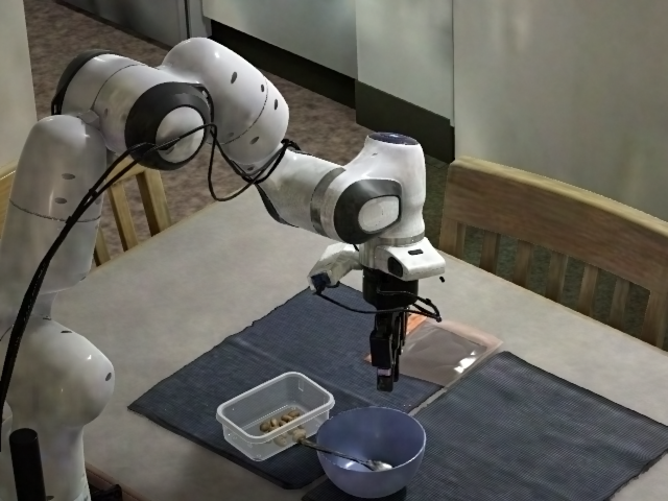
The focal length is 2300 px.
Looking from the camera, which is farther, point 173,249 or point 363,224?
point 173,249

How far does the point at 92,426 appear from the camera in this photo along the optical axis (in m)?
3.307

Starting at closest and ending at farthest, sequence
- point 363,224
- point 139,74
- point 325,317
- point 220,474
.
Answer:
point 139,74
point 363,224
point 220,474
point 325,317

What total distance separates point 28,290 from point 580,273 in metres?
2.589

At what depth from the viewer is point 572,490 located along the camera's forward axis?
3137mm

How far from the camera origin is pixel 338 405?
3.324 metres

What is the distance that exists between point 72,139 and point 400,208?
0.533 m

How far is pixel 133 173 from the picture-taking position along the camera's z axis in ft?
12.526

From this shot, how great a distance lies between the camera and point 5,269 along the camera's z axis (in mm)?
2707

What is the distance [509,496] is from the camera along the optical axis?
3.130 m

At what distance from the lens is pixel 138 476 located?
3.203 m

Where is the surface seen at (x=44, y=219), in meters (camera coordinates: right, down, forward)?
(-0.336, -0.036, 2.673)

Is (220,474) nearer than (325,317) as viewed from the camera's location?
Yes

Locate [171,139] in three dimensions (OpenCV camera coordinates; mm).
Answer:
(-188, -129, 2660)

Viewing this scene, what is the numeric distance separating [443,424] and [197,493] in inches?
14.58

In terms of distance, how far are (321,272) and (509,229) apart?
0.656 m

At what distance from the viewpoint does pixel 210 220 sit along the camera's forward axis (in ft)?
12.409
